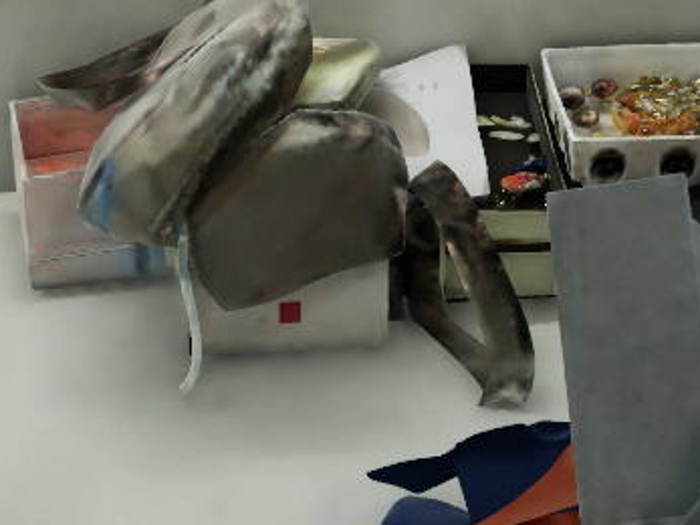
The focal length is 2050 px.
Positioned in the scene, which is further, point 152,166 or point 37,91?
point 37,91

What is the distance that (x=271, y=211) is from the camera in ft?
2.962

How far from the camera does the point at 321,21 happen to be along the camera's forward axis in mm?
1090

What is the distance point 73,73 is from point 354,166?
203mm

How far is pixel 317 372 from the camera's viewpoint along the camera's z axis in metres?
0.965

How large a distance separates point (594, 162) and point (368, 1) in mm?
158

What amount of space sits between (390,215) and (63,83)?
20.2 cm

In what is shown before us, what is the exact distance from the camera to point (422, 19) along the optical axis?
43.12 inches

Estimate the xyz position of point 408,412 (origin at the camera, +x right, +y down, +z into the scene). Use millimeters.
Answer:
(27, 68, 934)

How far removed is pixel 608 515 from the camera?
1.629 feet

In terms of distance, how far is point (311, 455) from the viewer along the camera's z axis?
0.909 meters

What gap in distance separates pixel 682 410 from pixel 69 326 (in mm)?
550

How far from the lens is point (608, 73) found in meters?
1.105

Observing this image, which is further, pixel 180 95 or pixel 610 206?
pixel 180 95

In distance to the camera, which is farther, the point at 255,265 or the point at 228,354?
the point at 228,354

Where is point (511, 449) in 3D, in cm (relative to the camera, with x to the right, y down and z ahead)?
(6.6, 7.7, 84.3)

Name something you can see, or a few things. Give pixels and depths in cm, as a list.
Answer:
- grey brown bag (287, 219): 90.7 cm

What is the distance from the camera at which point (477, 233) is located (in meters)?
0.946
